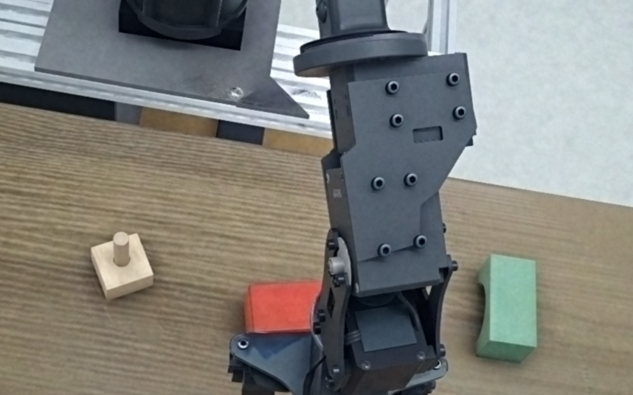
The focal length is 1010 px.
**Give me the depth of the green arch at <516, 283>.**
63.3cm

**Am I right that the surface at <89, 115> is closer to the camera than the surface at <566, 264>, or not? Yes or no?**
no

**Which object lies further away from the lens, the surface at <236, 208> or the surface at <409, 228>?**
the surface at <236, 208>

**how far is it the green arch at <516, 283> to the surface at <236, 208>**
18.5cm

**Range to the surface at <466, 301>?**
65.5cm

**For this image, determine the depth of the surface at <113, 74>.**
69.6cm

